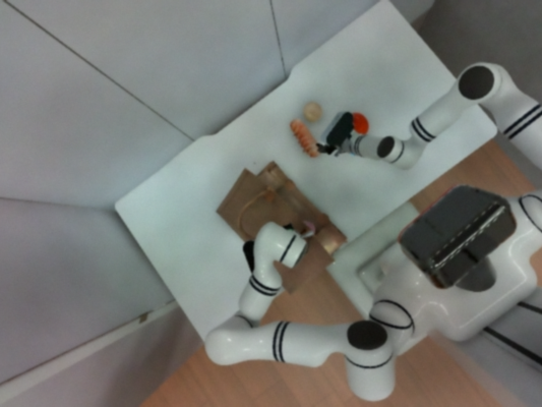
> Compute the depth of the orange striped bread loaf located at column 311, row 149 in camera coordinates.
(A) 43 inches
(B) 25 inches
A
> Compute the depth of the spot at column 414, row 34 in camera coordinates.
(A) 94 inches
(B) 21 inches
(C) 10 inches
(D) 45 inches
D
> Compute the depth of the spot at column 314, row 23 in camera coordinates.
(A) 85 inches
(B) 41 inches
B
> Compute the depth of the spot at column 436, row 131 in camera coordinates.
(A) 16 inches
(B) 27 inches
B
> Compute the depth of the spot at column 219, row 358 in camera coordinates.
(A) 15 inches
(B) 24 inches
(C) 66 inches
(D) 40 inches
B
